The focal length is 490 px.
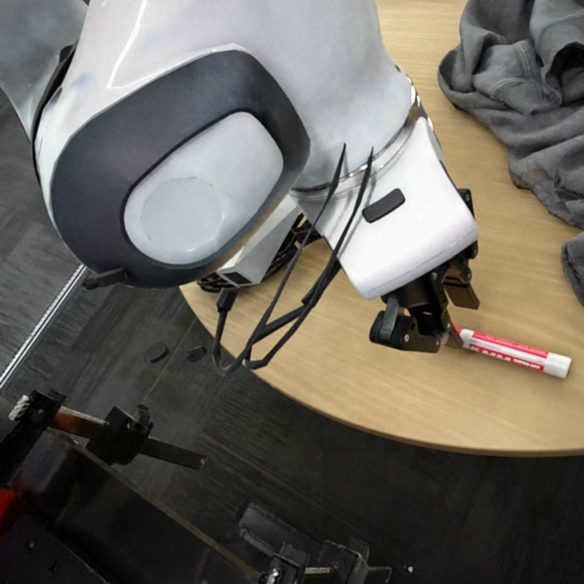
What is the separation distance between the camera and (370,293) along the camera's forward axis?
0.240 metres

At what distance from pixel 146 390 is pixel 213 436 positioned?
28.4 cm

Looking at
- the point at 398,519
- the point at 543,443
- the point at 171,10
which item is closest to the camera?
the point at 171,10

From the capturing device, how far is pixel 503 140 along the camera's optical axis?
20.90 inches

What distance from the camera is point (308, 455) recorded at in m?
1.237

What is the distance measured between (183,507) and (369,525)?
0.488 meters

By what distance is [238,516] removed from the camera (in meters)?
1.224

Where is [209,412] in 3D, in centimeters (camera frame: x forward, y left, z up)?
(138.6, 23.2, -33.8)

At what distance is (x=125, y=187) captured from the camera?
0.589 feet

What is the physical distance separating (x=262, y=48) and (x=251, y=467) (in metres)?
1.215

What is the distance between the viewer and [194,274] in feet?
0.716

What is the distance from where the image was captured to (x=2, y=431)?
373 mm

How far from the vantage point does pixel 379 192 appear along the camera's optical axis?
0.794 ft

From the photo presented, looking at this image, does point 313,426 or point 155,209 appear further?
point 313,426

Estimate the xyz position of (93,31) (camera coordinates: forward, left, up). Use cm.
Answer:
(18.5, 7.4, 9.7)

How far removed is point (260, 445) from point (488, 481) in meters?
0.552

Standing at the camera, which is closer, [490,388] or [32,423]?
[32,423]

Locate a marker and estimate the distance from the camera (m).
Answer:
(511, 354), 0.440 m
